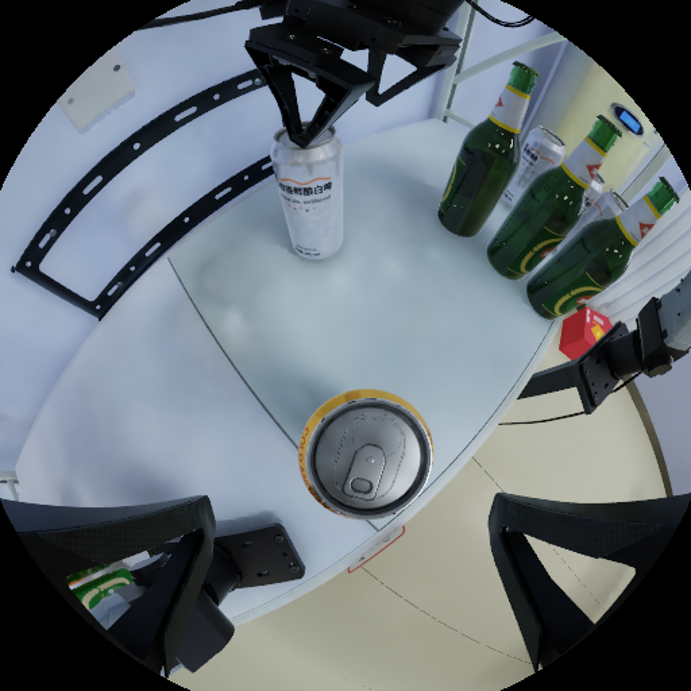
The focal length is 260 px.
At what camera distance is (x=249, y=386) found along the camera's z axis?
0.897 ft

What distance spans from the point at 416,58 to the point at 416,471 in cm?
22.2

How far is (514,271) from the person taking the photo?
294 mm

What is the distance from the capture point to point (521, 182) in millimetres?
306

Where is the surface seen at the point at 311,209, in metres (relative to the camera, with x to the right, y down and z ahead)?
(-0.033, -0.131, 0.228)

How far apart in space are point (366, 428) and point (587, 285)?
0.30 meters

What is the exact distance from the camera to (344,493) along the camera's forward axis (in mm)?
101

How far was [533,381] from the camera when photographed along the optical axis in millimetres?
458

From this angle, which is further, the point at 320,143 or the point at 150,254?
the point at 150,254

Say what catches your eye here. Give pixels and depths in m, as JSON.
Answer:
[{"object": "black wall bracket", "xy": [150, 134], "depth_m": 0.184}, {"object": "white can", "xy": [309, 173], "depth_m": 0.185}, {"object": "green beer bottle", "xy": [579, 266], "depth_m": 0.200}]

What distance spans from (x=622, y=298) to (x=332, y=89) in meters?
1.96

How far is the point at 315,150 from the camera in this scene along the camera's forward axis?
0.17 meters

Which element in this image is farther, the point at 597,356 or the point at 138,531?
the point at 597,356

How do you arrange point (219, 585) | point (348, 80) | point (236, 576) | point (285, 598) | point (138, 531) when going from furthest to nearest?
point (285, 598)
point (236, 576)
point (219, 585)
point (348, 80)
point (138, 531)

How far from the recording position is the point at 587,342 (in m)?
1.07

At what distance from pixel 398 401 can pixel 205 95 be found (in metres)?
0.41

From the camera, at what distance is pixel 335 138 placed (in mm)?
174

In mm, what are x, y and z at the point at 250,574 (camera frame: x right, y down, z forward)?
(-101, 242, 188)
